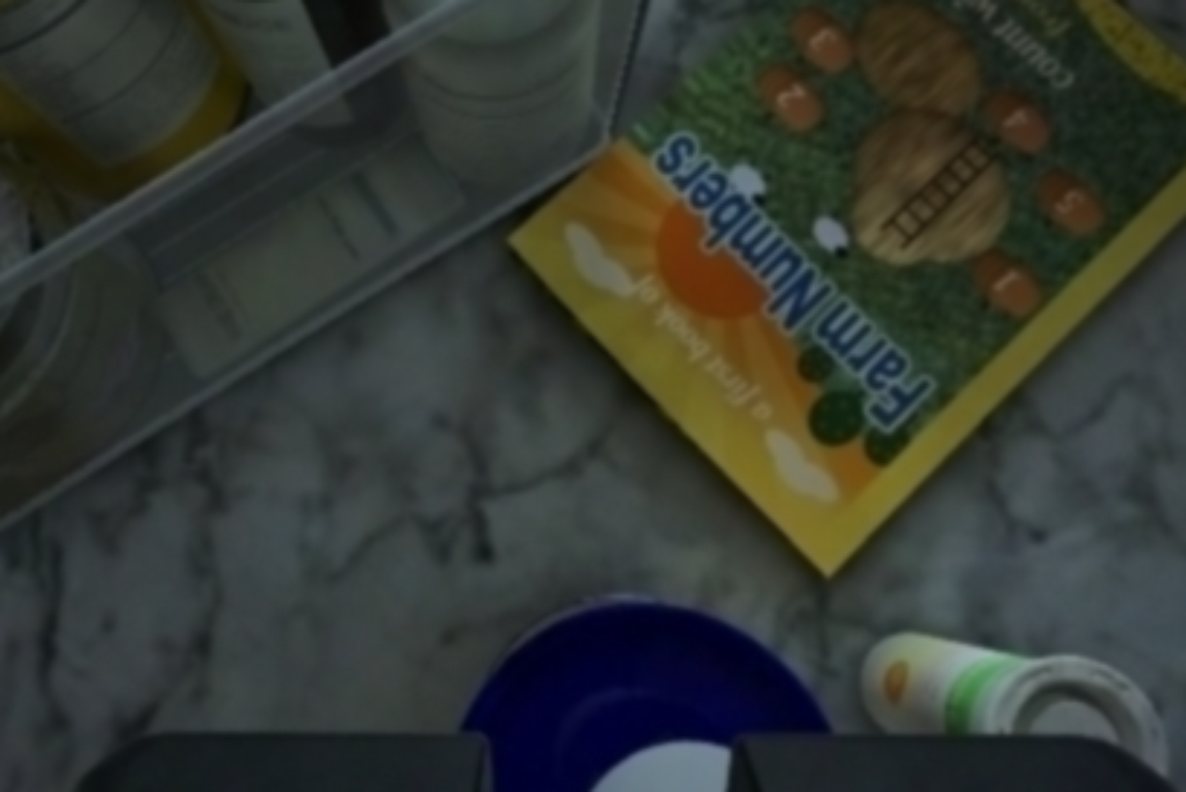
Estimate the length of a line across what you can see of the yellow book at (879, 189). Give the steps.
True size ≈ 12.9 cm
Opposite edges: (730, 40), (1046, 356)
Apparent size = √((1046 − 730)² + (356 − 40)²) = 447 px
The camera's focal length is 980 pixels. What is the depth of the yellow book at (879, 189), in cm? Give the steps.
Depth = focal length × true size ÷ apparent size = 980 × 12.9 ÷ 447 = 28.3 cm
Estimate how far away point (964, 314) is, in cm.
28.4
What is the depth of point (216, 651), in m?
0.28
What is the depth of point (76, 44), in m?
0.22
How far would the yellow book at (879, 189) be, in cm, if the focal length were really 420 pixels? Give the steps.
Depth = focal length × true size ÷ apparent size = 420 × 12.9 ÷ 447 = 12.1 cm
